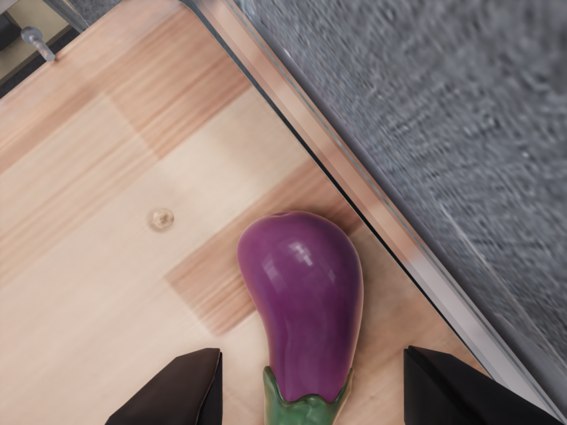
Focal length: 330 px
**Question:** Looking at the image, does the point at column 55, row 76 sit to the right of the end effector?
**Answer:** No

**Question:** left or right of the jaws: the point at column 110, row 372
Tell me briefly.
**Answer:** Left for the point at column 110, row 372.

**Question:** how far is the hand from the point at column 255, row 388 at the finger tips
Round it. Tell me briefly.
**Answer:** The gap is 0.03 metres.

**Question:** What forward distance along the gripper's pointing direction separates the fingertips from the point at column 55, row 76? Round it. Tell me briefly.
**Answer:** The point at column 55, row 76: 0.02 metres.

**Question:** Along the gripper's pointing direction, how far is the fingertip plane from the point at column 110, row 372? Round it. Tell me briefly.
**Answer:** 0.02 metres in the pointing direction.

